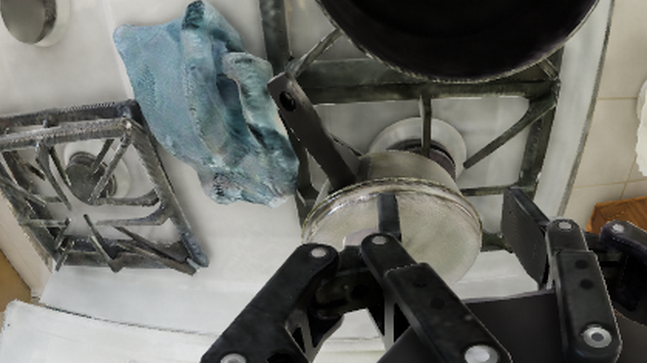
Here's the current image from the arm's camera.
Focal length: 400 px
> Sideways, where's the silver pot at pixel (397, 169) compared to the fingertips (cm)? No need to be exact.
Left 1 centimetre
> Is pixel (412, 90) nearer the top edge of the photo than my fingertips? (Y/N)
Y
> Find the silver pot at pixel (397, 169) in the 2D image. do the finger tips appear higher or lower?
Lower
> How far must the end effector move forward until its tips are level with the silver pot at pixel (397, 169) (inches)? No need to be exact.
Approximately 6 inches
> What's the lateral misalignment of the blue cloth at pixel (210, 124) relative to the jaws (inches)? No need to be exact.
Left 6 inches
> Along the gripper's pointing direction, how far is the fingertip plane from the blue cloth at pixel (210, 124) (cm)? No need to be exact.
Approximately 14 centimetres
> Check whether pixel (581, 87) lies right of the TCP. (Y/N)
Y
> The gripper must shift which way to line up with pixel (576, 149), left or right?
Right
